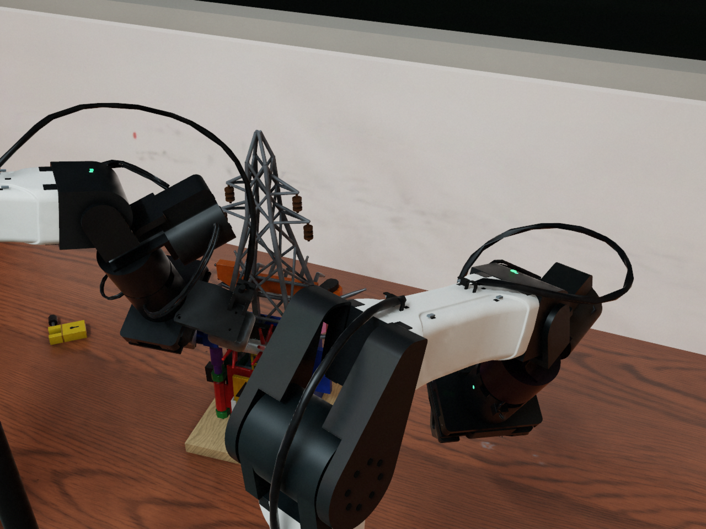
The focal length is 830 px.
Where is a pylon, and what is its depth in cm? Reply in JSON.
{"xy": [282, 220], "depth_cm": 98.4}
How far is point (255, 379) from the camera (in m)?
0.523
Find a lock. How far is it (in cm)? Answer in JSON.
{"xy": [70, 330], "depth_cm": 129.1}
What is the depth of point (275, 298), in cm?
108.3
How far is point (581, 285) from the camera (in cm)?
74.6
